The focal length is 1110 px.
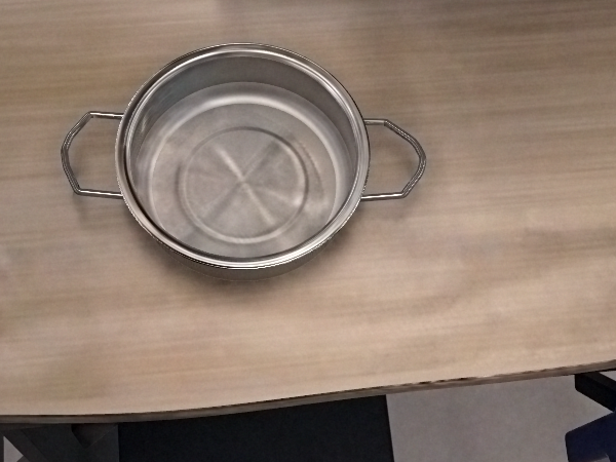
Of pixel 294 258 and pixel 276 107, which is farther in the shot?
pixel 276 107

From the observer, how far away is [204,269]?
0.441 metres

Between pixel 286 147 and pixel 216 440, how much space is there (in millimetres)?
386

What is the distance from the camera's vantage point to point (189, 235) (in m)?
0.458

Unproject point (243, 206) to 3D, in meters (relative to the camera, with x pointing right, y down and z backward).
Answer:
(-0.027, -0.010, -0.463)

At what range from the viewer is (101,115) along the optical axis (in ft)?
1.476

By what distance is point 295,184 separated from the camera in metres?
0.468

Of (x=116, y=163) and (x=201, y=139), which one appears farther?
(x=201, y=139)

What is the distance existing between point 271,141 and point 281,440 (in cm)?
38.4

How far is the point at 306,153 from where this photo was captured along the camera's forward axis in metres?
0.475

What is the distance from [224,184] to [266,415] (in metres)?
0.382

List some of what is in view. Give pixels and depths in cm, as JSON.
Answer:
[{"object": "silver metal pot", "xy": [235, 133], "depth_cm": 47.7}]

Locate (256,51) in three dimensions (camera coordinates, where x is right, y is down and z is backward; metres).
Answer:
(-0.021, -0.074, -0.459)

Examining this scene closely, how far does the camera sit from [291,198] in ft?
1.528

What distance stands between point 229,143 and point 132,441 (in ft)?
1.287

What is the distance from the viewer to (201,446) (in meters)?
0.805

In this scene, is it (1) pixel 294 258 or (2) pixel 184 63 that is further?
(2) pixel 184 63

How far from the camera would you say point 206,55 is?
1.502 feet
